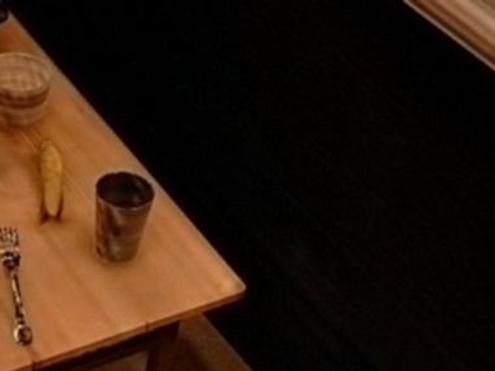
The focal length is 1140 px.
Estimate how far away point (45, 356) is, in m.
1.312
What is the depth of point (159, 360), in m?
1.546
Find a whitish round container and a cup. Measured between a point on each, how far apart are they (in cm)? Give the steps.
Whitish round container: at (29, 87), depth ≈ 163.9 cm
Cup: at (119, 193), depth ≈ 142.9 cm
Offset in the image plane ≈ 22.4 cm
Depth offset = 163.9 − 142.9 = 21.0 cm
Total distance = √(offset in the image plane² + depth offset²) = √(22.4² + 21.0²) = 30.7 cm
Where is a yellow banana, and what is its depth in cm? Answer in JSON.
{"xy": [52, 160], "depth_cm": 151.7}
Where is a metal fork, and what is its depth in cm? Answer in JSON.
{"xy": [22, 334], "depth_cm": 132.7}
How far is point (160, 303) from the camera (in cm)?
140.5
